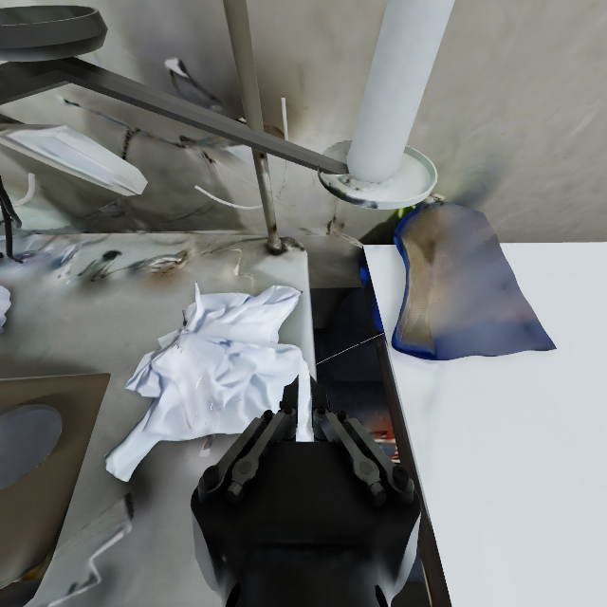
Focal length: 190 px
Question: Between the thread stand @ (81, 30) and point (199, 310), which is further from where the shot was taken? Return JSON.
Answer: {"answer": "point (199, 310)"}

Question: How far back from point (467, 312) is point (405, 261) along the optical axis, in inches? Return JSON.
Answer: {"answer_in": 2}

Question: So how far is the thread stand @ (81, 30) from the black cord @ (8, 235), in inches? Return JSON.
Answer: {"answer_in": 12}

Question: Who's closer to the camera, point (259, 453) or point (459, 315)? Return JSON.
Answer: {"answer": "point (259, 453)"}

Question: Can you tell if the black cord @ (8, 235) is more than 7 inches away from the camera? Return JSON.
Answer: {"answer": true}

